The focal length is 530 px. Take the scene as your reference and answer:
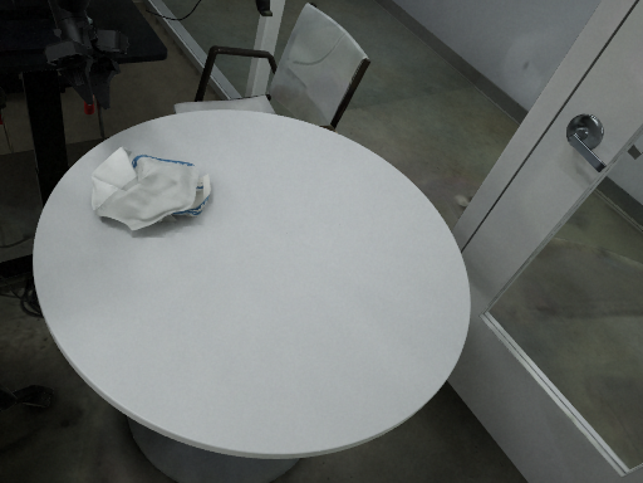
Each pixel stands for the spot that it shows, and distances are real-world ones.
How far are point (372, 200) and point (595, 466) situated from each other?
3.210 feet

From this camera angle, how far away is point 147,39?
4.300ft

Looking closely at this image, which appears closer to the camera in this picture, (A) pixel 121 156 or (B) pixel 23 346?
(A) pixel 121 156

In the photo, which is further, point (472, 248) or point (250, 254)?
point (472, 248)

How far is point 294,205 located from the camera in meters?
1.207

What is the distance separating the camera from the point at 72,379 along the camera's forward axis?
1.534 m

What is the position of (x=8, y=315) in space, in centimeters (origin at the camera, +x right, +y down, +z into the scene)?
(-95.1, 22.3, 161.0)

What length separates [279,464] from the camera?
4.954 ft

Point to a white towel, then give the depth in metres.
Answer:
(145, 186), 1.000 metres

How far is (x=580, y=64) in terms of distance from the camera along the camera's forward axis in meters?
1.204

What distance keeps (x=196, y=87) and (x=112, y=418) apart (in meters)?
1.708

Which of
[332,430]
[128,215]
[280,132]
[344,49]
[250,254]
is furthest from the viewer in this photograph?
[344,49]

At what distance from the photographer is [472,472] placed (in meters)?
1.675

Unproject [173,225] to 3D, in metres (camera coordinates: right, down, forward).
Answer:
(-0.300, -0.032, 1.078)

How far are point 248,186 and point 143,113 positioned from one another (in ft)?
4.674

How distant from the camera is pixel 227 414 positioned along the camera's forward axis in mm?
848

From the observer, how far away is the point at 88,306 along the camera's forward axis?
912mm

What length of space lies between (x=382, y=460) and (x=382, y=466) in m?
0.015

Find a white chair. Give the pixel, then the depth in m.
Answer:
(312, 54), 1.787 m
